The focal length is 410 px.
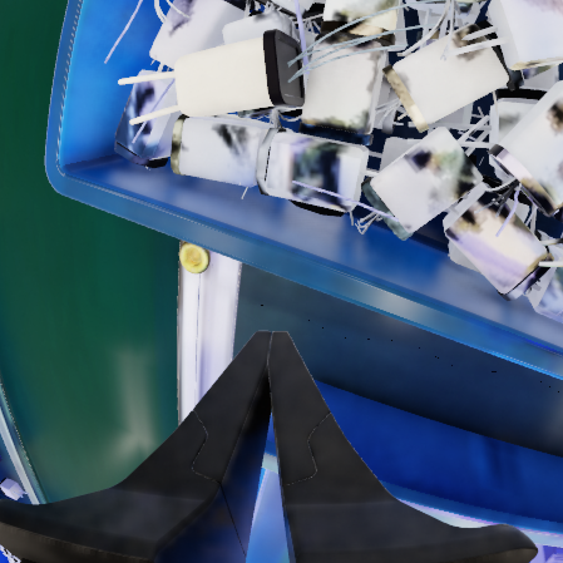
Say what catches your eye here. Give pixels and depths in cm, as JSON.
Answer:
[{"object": "white motor", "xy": [231, 83], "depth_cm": 13.0}]

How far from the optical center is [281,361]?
0.090m

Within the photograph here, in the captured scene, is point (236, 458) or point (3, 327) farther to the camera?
point (3, 327)

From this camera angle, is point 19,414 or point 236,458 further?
point 19,414

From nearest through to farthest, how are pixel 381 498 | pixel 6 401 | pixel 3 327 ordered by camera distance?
pixel 381 498 → pixel 3 327 → pixel 6 401

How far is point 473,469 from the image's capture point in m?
0.200

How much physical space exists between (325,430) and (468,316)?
82 mm

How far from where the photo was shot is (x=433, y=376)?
0.749ft

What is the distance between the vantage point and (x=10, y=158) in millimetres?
288

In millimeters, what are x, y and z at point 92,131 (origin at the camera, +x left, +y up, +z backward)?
(93, 73, -177)

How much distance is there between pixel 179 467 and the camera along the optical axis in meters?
0.061

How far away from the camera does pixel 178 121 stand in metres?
0.171

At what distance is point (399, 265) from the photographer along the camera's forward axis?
15.5cm

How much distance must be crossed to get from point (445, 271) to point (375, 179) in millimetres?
50

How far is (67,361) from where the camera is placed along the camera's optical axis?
351 millimetres

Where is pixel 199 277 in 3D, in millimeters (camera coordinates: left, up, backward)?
(52, 2, -257)

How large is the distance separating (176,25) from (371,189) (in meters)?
0.113

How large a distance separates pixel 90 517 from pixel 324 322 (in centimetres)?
20.4
